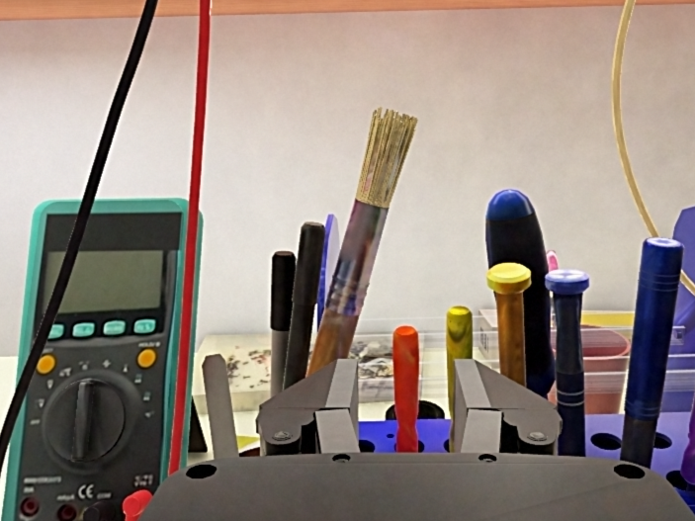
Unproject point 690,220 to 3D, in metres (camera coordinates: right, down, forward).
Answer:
(0.186, -0.021, 0.343)

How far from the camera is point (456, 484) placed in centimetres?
10.2

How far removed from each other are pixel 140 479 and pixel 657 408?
0.240 meters

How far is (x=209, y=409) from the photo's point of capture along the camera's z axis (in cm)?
23.6

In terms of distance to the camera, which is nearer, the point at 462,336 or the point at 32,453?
the point at 462,336

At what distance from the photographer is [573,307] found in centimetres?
22.6

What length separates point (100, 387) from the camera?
13.49 inches

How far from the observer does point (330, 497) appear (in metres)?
0.099

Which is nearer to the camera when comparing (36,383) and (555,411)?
(555,411)

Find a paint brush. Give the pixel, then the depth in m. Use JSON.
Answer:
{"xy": [389, 150], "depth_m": 0.232}

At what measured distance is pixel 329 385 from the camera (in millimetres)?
181

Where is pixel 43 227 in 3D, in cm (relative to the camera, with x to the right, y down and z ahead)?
(-16.1, -1.8, 36.4)

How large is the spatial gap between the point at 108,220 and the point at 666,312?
278 millimetres

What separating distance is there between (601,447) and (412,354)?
0.098 meters

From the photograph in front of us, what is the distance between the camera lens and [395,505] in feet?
0.317

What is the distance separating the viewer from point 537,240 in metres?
0.238

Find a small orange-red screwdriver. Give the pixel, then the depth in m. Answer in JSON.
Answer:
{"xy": [402, 395], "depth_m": 0.258}

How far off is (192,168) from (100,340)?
0.536 ft

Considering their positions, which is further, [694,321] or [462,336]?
[694,321]
